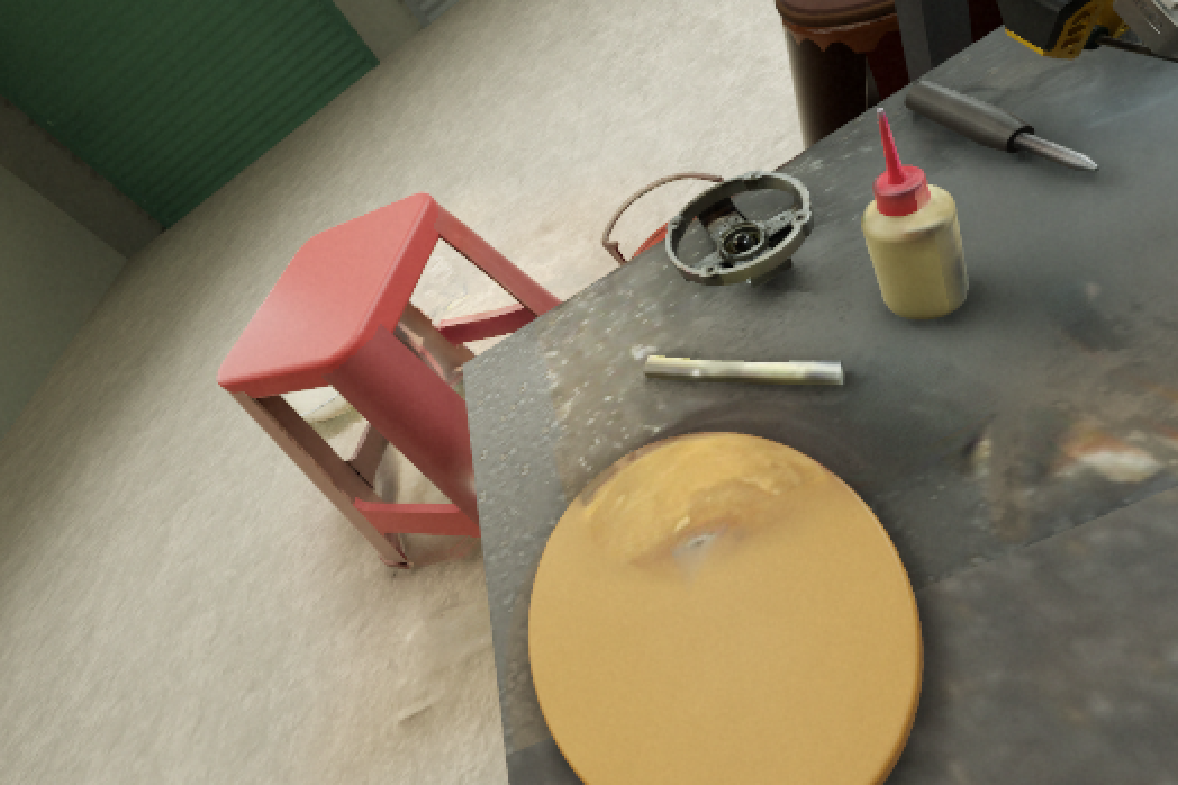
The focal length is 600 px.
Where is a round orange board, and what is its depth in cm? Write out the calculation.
Location: (772, 682)
Endpoints: (528, 644), (921, 644)
Size in pixels = 921 - 528 = 393 px
Actual size ≈ 19.3 cm
Distance = focal length × actual size / size in pixels = 600 × 19.3 / 393 = 29.5 cm
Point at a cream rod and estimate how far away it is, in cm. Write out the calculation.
Location: (666, 367)
Endpoints: (643, 368), (845, 373)
Size in pixels = √((845 - 643)² + (373 - 368)²) = 202 px
Actual size ≈ 13.0 cm
Distance = focal length × actual size / size in pixels = 600 × 13.0 / 202 = 38.6 cm
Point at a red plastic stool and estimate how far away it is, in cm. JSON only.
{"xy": [336, 318], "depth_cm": 75.7}
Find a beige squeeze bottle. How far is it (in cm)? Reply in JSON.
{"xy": [929, 255], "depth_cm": 31.3}
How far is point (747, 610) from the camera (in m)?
0.294
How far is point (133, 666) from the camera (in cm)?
135.3
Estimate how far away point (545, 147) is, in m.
1.885
